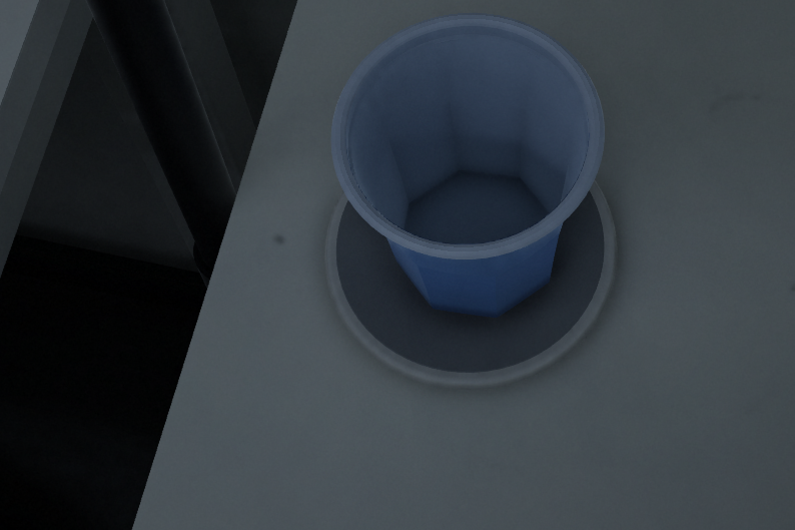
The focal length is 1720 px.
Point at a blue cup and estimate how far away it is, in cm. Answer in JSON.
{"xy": [450, 182], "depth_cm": 52.9}
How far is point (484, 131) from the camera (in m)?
0.506
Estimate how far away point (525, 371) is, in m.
0.507
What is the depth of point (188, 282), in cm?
127.2
